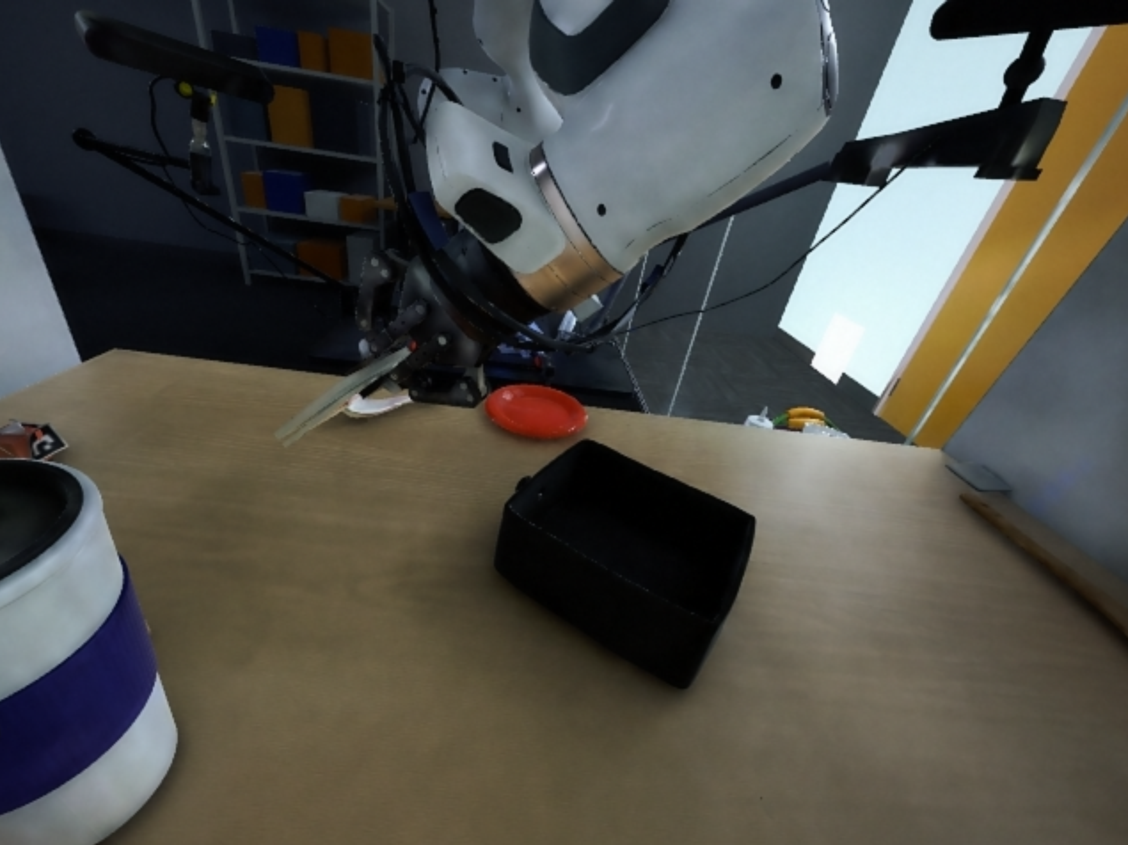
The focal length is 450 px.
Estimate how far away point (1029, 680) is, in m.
0.344
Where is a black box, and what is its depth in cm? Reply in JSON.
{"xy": [663, 545], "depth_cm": 41.2}
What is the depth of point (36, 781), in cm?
16.3
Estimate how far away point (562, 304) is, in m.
0.275
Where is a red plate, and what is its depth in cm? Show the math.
Pixel: (565, 418)
Edge pixels: (486, 411), (585, 411)
Apparent span = 585 − 486 = 99 px
Actual span ≈ 13.1 cm
Depth = focal length × actual span / apparent span = 450 × 13.1 / 99 = 59.5 cm
